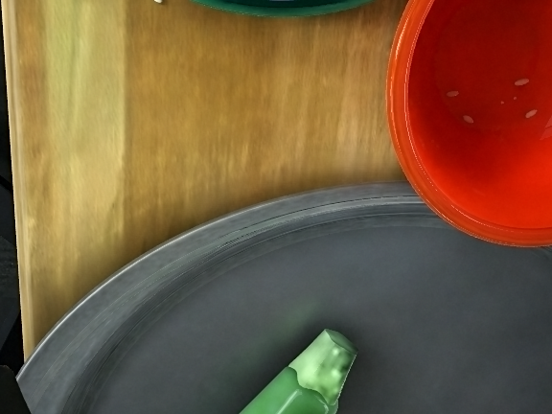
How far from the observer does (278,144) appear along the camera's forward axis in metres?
0.23

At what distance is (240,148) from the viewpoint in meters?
0.23

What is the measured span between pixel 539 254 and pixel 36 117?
0.707 feet

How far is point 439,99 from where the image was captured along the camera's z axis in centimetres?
22.9

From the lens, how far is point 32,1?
0.20 meters

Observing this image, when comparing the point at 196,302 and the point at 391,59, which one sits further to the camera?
the point at 196,302

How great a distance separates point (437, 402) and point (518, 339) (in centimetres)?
4.9

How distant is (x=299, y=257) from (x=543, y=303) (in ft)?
0.39

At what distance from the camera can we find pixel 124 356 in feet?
0.84

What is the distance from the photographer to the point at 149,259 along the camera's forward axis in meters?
0.23

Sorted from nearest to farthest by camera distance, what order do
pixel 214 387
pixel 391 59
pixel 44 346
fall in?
pixel 391 59
pixel 44 346
pixel 214 387

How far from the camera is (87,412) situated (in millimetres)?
266

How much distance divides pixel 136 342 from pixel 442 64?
168mm

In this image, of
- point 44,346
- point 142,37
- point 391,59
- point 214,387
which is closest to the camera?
point 391,59

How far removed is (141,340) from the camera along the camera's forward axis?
25.5cm

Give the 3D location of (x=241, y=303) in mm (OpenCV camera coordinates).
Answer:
(-14, 41, 255)

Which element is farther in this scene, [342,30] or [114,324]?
[114,324]

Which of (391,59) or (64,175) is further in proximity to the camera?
(64,175)

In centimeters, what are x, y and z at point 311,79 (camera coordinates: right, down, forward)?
(1.4, -4.8, 22.5)

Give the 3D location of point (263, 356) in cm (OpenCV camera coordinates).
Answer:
(-0.6, 6.6, 26.6)

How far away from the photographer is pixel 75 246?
23.8cm

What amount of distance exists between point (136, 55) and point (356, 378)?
0.564 feet
